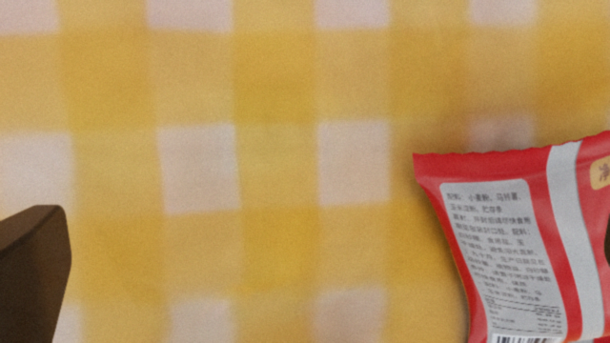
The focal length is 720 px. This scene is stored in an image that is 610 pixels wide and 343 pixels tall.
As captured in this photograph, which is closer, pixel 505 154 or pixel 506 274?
pixel 505 154

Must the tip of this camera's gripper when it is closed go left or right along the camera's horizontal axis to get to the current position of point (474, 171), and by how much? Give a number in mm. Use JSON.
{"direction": "right", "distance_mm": 50}

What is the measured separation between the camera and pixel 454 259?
26.3 cm

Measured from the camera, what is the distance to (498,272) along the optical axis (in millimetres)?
252

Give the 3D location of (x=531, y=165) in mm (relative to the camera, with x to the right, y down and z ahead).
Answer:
(73, -2, 234)

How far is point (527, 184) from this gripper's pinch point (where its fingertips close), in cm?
14.1

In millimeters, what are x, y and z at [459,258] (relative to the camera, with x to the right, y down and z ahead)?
(55, 31, 258)

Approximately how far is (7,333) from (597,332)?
227 millimetres

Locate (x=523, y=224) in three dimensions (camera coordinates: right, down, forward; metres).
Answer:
(0.072, 0.018, 0.240)

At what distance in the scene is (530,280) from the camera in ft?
0.815

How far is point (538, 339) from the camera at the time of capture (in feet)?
0.872

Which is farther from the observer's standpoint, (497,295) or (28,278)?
(497,295)

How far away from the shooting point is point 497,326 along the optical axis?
26.4cm

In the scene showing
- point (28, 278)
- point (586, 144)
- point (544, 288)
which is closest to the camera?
point (28, 278)

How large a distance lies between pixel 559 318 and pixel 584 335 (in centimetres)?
1.6

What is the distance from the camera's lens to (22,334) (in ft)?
0.303

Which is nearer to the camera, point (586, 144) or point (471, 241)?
point (586, 144)

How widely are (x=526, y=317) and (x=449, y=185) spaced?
5.9 cm

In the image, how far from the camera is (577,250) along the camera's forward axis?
23.8 cm

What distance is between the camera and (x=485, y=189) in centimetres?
24.0

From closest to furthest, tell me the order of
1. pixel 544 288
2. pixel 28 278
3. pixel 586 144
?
1. pixel 28 278
2. pixel 586 144
3. pixel 544 288

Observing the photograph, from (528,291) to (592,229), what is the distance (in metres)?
0.032

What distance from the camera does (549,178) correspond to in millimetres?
235

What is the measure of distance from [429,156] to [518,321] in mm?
73

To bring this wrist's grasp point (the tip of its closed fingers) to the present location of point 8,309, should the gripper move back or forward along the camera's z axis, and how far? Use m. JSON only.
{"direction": "back", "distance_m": 0.024}

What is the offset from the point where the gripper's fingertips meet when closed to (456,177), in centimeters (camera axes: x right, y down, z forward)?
(4.5, -0.7, 12.9)

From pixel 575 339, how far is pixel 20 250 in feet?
0.747
